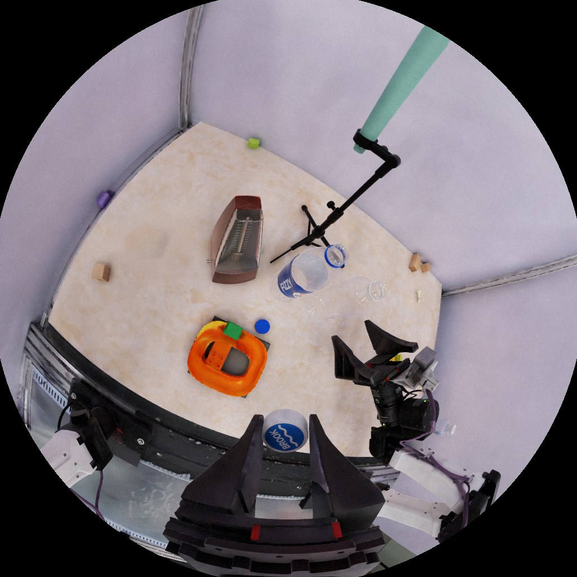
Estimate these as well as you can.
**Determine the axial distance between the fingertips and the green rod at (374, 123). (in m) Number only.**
0.056

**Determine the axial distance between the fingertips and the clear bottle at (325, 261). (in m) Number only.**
0.127

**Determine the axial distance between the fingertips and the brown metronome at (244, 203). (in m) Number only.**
0.109

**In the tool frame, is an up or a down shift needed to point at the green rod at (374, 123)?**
up

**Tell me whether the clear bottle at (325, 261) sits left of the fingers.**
no

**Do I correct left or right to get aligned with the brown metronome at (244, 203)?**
left

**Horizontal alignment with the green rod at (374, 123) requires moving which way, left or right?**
right

